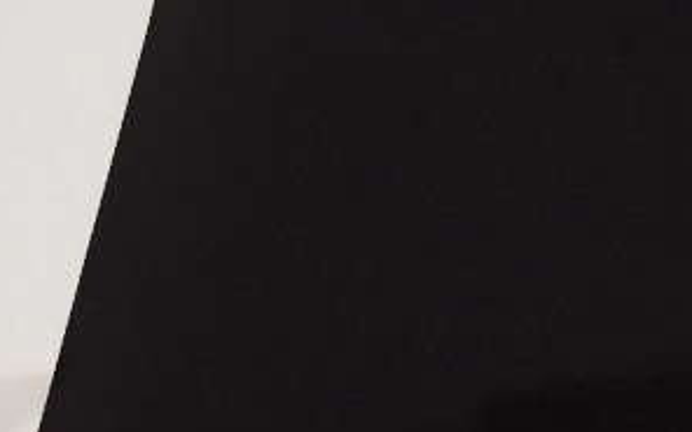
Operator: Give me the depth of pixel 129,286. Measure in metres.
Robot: About 0.284 metres.
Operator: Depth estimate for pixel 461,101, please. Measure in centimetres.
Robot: About 20.5 centimetres.
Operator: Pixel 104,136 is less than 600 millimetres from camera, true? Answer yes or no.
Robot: Yes.
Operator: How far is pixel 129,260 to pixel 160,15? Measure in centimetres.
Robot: About 8.8 centimetres.
